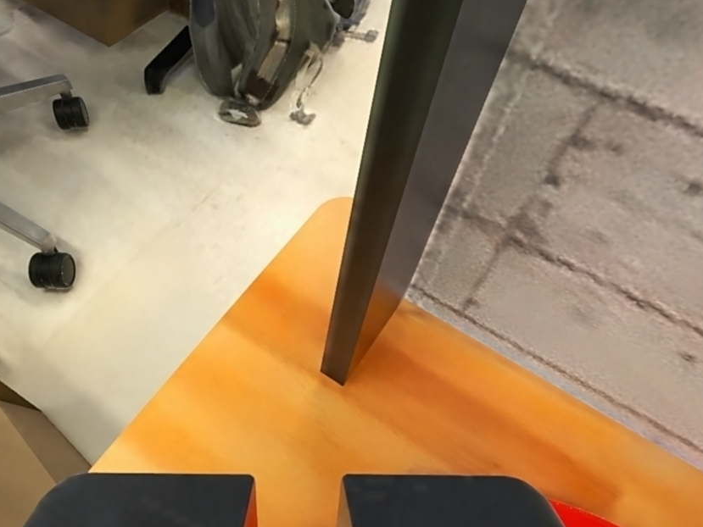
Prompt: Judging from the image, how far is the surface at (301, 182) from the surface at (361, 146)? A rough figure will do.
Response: 16 centimetres

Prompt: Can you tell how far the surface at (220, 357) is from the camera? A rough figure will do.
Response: 20 centimetres

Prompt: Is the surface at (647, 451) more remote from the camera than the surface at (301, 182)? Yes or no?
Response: No

